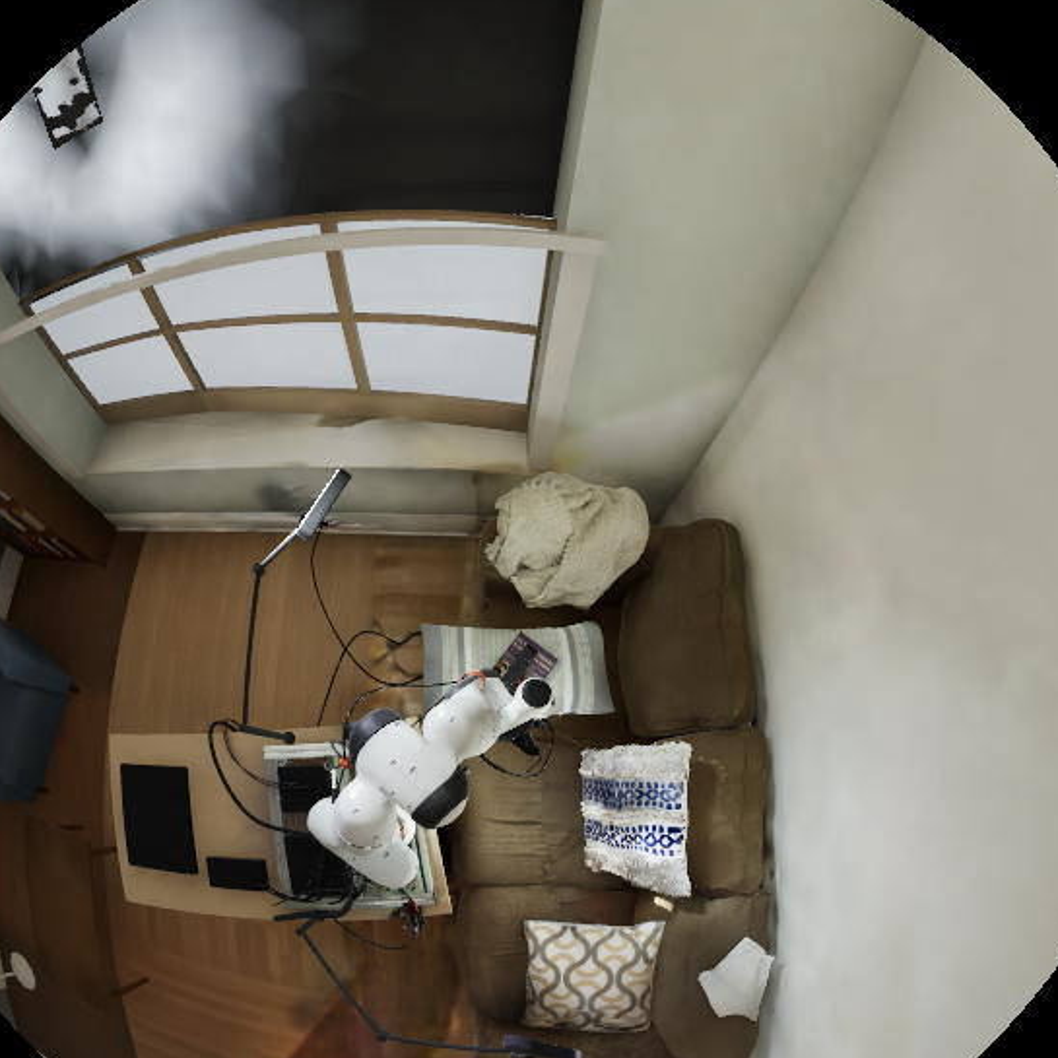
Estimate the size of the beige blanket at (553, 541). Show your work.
Actual size: about 48.7 cm
Edge pixels: (497, 529), (637, 560)
Size in the image = sqrt((637 - 497)^2 + (560 - 529)^2) = 143 px
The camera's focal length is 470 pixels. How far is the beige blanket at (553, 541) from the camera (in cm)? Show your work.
Distance = focal length * actual size / size in the image = 470 * 48.7 / 143 = 160.1 cm
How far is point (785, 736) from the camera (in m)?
1.166
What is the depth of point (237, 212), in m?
1.033
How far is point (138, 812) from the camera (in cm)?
104.0
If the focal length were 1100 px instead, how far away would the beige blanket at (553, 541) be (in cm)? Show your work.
Distance = focal length * actual size / size in the image = 1100 * 48.7 / 143 = 374.6 cm
